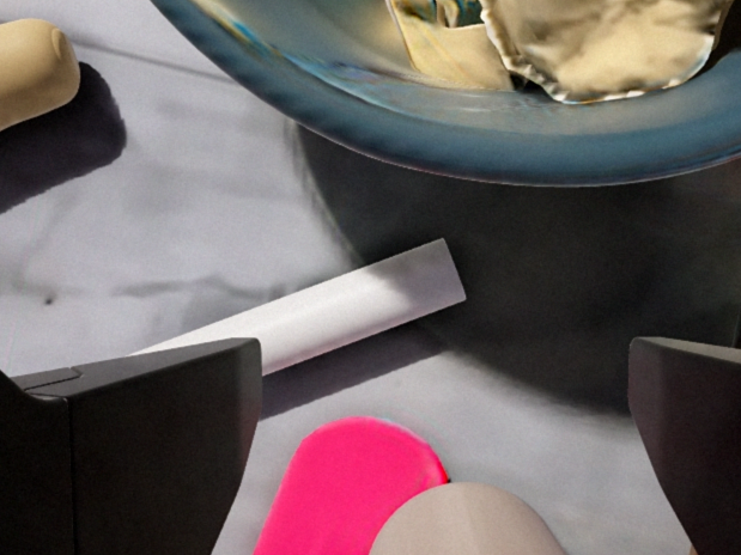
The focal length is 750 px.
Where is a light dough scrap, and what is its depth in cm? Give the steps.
Location: (477, 63)
Edges: (389, 11), (521, 89)
Size in the image = √((521 - 389)² + (89 - 11)²) = 153 px
Actual size ≈ 4.8 cm
Depth = focal length · actual size / size in the image = 750 · 4.8 / 153 = 23.5 cm
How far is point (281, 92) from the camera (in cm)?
15.8
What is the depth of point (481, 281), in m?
0.240
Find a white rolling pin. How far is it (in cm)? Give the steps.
Location: (293, 319)
Edges: (287, 295), (310, 357)
Size in the image = √((310 - 287)² + (357 - 295)²) = 66 px
Actual size ≈ 2.0 cm
Depth = focal length · actual size / size in the image = 750 · 2.0 / 66 = 22.7 cm
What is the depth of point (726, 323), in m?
0.238
